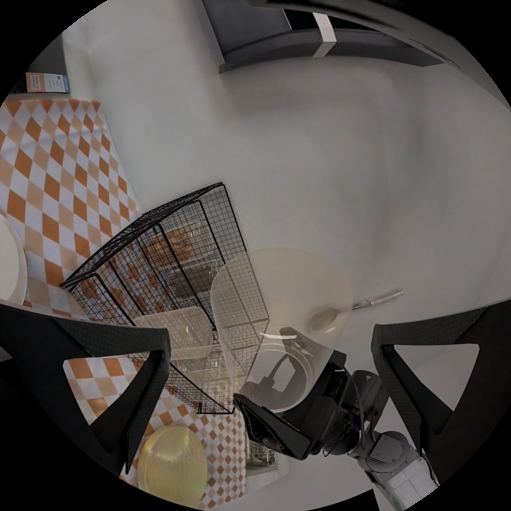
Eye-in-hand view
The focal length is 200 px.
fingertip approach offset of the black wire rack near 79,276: 94 mm
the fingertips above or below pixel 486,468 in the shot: above
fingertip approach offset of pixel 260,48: 152 mm
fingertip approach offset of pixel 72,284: 101 mm
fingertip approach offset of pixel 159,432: 149 mm
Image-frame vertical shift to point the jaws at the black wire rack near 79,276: up
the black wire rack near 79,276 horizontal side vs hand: left
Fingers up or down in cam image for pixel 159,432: down
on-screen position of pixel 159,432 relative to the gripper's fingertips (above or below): below
